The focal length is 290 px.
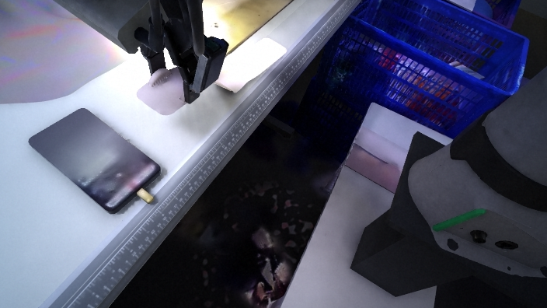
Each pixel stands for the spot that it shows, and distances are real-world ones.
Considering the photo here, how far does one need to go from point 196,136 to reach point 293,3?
444 mm

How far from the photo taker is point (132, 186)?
0.344m

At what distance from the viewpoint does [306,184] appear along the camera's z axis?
1282 mm

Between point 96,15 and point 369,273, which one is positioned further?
point 369,273

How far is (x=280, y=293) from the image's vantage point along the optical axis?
1.020m

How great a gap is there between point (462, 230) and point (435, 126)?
2.352 feet

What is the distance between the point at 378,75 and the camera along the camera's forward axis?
3.411ft

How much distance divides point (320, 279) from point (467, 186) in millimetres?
385

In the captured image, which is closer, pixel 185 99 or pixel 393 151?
pixel 185 99

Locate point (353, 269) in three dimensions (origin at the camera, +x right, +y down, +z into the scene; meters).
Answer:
(0.176, 0.253, 0.649)

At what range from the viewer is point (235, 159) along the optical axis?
4.203 feet

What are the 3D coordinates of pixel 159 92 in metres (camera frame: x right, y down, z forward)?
(-0.145, -0.078, 0.365)

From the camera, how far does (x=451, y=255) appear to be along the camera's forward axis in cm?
38.9

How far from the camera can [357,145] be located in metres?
0.864

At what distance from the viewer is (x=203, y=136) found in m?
0.420

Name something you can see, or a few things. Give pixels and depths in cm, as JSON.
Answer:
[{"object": "pale fabric strip", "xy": [268, 50], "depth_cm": 55.5}, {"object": "blue plastic basket", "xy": [491, 91], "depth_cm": 82.8}]

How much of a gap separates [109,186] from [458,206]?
0.424 metres

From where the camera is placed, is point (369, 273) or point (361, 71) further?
point (361, 71)
